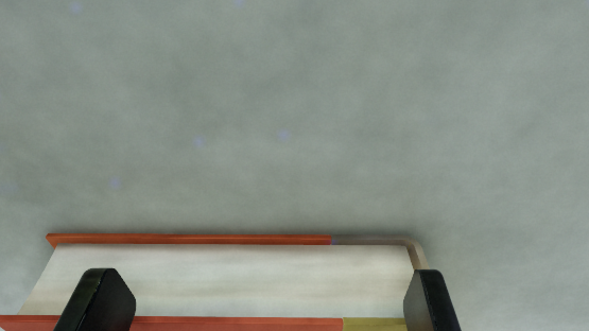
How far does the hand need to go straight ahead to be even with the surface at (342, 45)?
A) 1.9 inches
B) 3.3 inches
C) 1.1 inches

C) 1.1 inches

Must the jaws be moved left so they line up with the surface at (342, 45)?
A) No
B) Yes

A) No

